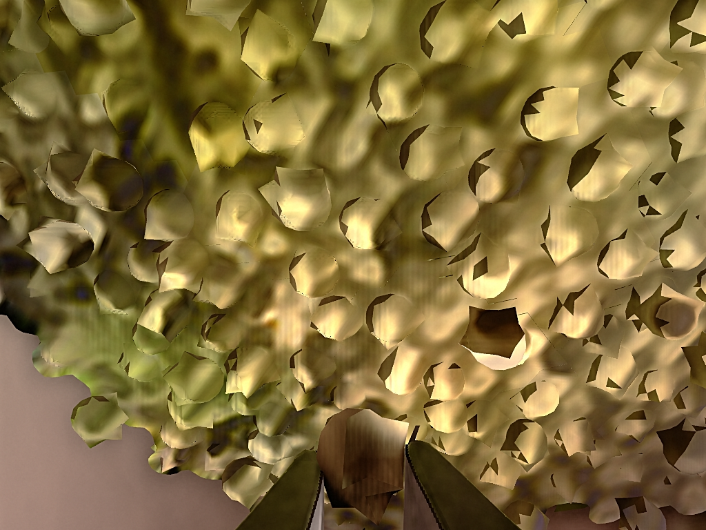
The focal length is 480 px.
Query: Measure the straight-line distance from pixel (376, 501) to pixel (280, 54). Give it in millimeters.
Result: 89
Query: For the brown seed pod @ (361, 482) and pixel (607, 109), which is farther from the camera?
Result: pixel (607, 109)
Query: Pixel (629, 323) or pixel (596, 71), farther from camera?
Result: pixel (629, 323)
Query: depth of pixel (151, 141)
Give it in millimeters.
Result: 120
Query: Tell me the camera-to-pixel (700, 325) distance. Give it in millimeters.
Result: 146
